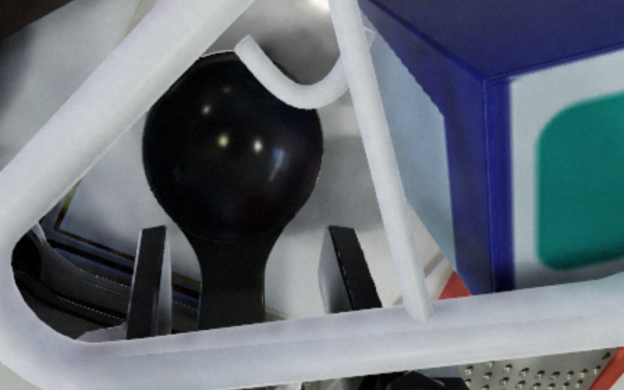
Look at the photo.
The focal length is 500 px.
Of the surface at column 443, row 290 and the surface at column 244, row 24, the one in front from the camera's view is the surface at column 244, row 24.
The segment joining the surface at column 169, row 158 and the surface at column 244, row 24 has a length of 4 cm.
The surface at column 244, row 102 sits 12 cm from the camera.
The distance between the camera and the surface at column 169, row 158 comes out to 12 cm.
The surface at column 520, row 386 is at a depth of 18 cm.
Relative to the camera, the surface at column 387, row 109 sits at a depth of 10 cm.
The distance from the camera to the surface at column 353, row 185 is 15 cm.
A string stretched from the surface at column 520, row 386 to the surface at column 387, row 109 would measure 12 cm.
